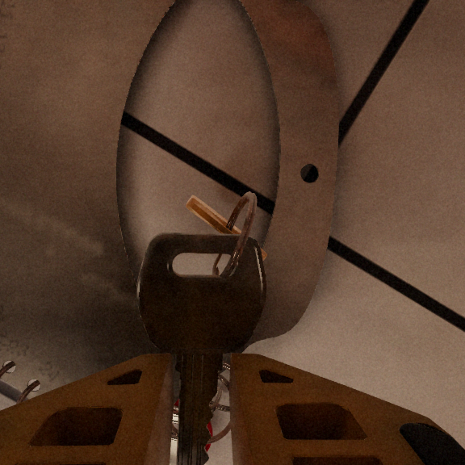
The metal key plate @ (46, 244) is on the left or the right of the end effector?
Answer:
From what I can see, left.
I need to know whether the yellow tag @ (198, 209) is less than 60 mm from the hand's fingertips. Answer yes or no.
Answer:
Yes.
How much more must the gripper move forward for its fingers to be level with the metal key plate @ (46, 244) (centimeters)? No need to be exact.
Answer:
6 cm from the fingertips.
